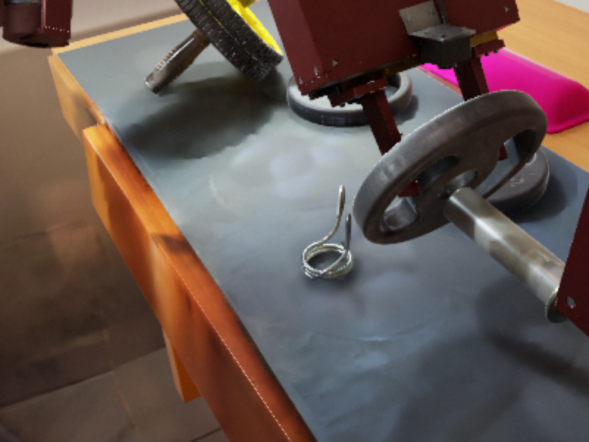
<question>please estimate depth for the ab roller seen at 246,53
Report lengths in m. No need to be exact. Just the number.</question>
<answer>0.85</answer>
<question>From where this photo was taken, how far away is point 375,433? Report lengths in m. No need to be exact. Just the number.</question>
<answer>0.50</answer>
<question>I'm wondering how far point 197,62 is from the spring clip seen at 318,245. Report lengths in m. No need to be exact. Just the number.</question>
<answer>0.45</answer>
